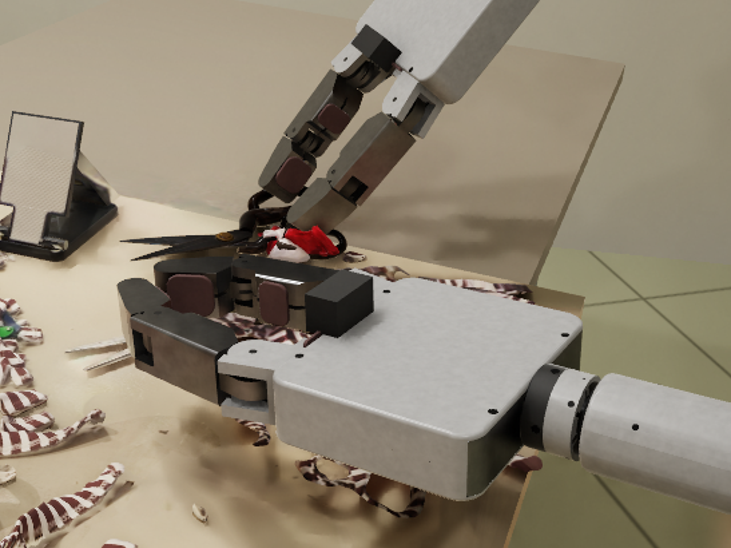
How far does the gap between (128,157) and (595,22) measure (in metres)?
1.60

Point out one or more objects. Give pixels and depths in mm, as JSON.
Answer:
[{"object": "black folding stand", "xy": [36, 151], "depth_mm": 936}, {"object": "large black scissors", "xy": [297, 251], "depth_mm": 968}]

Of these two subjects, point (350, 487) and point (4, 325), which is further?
point (4, 325)

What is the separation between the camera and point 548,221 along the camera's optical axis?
109.7 centimetres

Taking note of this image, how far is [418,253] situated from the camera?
101.2 centimetres

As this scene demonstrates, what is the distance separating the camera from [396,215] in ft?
3.55

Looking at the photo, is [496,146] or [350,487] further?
[496,146]

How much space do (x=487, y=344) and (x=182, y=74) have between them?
899 millimetres

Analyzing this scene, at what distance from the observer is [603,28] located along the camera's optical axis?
249.8 cm

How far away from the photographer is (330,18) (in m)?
1.71

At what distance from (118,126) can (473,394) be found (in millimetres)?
777

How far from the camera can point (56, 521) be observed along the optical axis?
0.65 metres

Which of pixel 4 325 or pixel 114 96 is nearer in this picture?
pixel 4 325

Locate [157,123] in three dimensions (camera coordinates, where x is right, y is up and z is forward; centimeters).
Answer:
(-23.6, 17.0, 125.4)

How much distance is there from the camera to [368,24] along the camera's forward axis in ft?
3.32

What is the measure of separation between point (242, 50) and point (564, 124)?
0.47 metres

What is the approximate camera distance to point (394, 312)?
663 millimetres

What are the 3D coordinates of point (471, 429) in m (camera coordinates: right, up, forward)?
(0.052, -0.077, 0.543)
